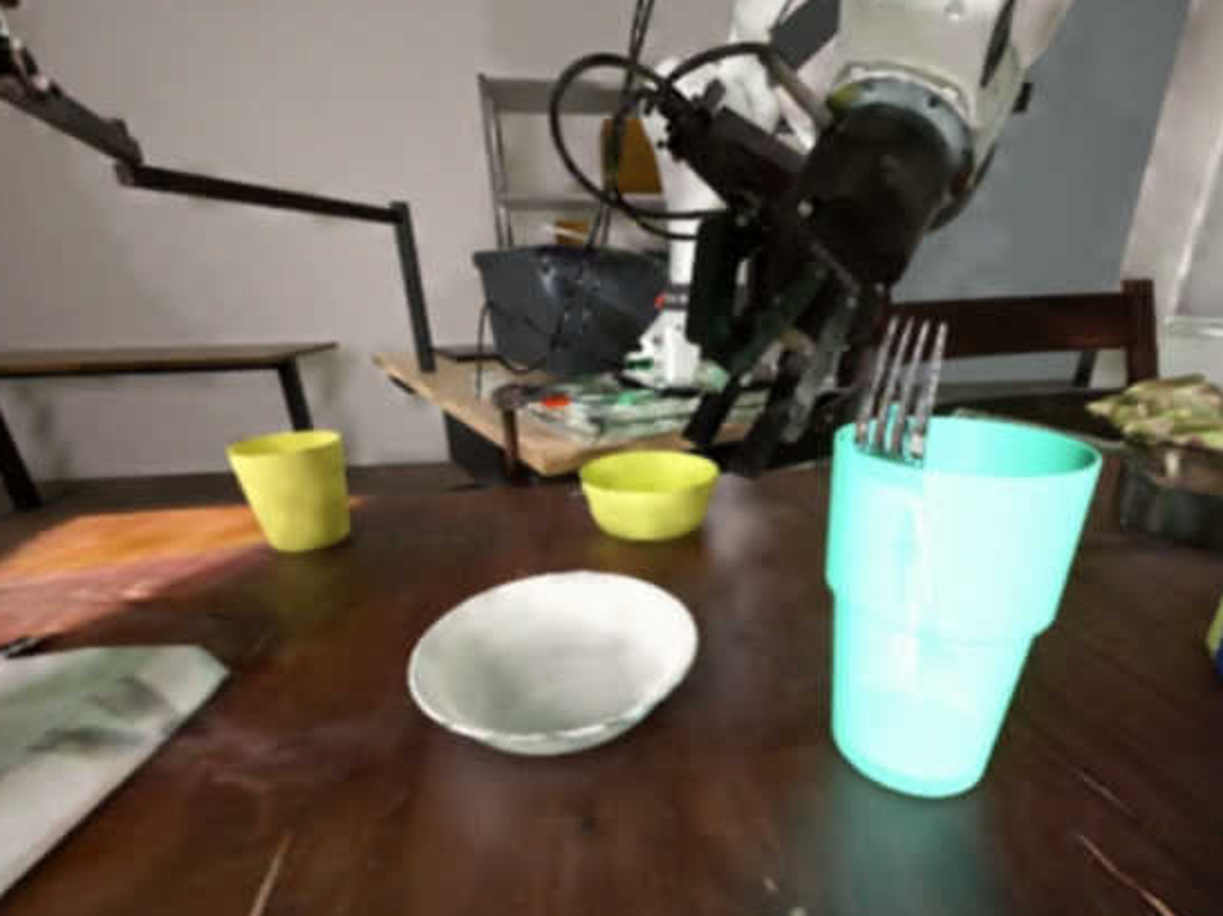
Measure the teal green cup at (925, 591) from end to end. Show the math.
True span ≈ 15.7 cm
Endpoints: (870, 776), (977, 419)
Span in pixels = √((977 − 870)² + (776 − 419)²) = 373 px
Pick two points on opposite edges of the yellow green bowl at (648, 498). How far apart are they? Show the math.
True span ≈ 10.0 cm
Endpoints: (586, 494), (710, 494)
Span in pixels = 710 − 586 = 124 px
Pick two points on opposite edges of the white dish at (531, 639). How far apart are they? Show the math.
True span ≈ 13.1 cm
Endpoints: (409, 687), (696, 640)
Span in pixels = √((696 − 409)² + (687 − 640)²) = 291 px
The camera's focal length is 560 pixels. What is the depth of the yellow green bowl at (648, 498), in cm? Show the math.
Distance = focal length × true span / span in pixels = 560 × 10.0 / 124 = 45.2 cm
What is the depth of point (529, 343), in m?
1.019
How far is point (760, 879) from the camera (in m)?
0.198
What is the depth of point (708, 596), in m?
0.379
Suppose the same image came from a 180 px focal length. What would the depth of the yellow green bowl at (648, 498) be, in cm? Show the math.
Distance = focal length × true span / span in pixels = 180 × 10.0 / 124 = 14.5 cm
